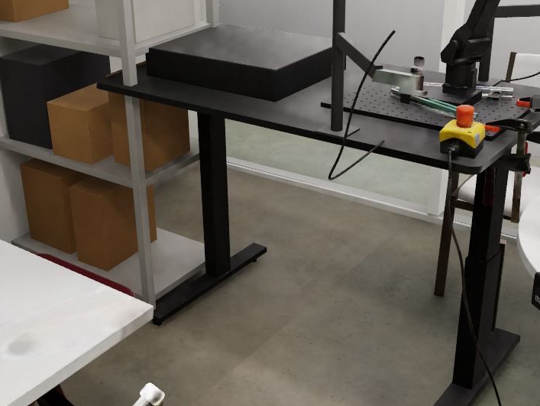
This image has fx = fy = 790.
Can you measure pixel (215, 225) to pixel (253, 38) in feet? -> roughly 2.2 feet
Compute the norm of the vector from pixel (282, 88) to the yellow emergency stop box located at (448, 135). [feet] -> roughly 1.8 feet
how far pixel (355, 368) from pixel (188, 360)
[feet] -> roughly 1.7 feet
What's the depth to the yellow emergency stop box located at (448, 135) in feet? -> roughly 5.7 feet
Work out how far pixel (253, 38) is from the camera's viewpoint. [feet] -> roughly 7.8 feet
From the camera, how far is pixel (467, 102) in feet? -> roughly 6.5 feet
